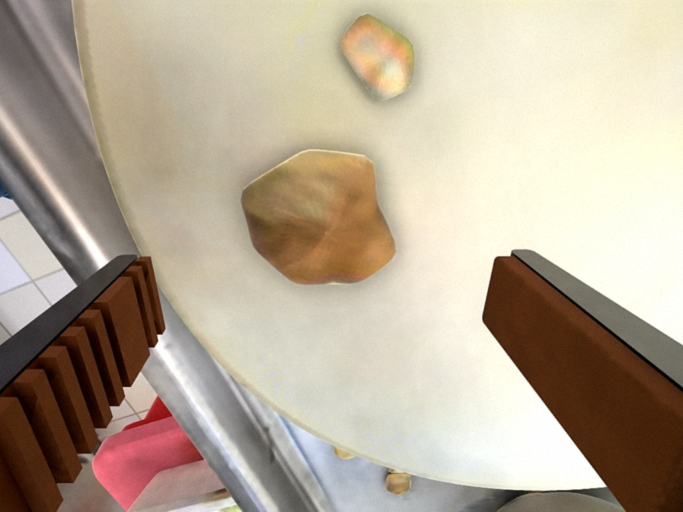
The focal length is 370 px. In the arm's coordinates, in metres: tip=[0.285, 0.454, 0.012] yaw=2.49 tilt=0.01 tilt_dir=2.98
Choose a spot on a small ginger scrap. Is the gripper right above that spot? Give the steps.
Small ginger scrap: at (387, 67)
Going straight down, the gripper lands at: (315, 220)
Offset right in the image ≈ 0.020 m
Offset up in the image ≈ 0.041 m
Image right, in the arm's axes = (cos(yaw), sin(yaw)) = (cos(2.49), sin(2.49)) = (-0.795, 0.606)
Image up, in the arm's axes = (-sin(yaw), cos(yaw)) = (-0.606, -0.795)
Move = offset right * image right + offset up * image up = 0.020 * (-0.795, 0.606) + 0.041 * (-0.606, -0.795) = (-0.041, -0.020) m
Target = tip + move = (0.285, 0.454) + (-0.041, -0.020) = (0.244, 0.434) m
Length of the move = sqrt((-0.041)^2 + (-0.020)^2) = 0.046 m
Lined up (within 0.02 m)? 0.046 >= 0.02, so no
